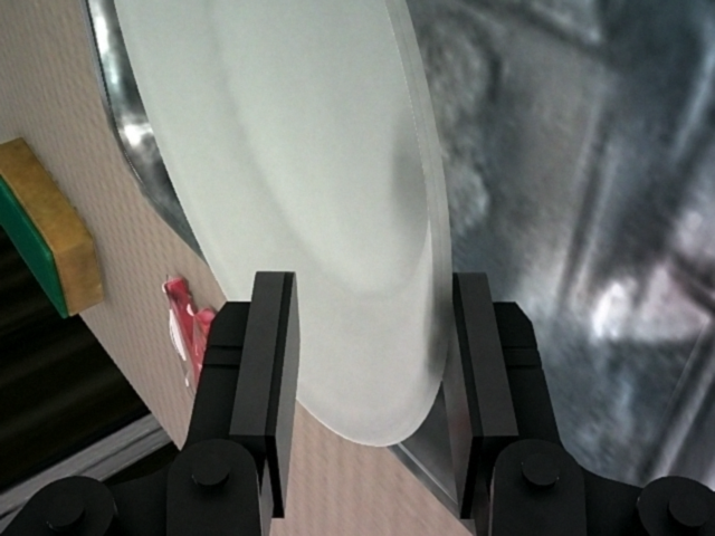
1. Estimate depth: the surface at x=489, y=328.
Maybe 0.135 metres.
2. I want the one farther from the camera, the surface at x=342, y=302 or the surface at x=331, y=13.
The surface at x=342, y=302 is the more distant one.
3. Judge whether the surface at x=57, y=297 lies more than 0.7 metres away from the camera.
No.
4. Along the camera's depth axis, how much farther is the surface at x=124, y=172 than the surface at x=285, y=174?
by 0.157 metres
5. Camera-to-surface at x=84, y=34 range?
It's roughly 0.362 metres from the lens.
